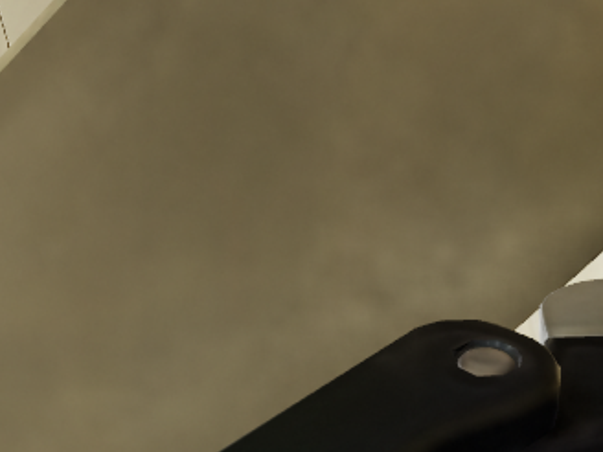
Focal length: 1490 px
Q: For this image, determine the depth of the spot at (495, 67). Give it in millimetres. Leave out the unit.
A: 132
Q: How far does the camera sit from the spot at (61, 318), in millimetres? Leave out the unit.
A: 135
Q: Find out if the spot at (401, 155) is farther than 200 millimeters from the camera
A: No
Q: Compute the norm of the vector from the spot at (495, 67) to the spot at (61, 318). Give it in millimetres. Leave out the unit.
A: 45
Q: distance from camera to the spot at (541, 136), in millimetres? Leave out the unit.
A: 138
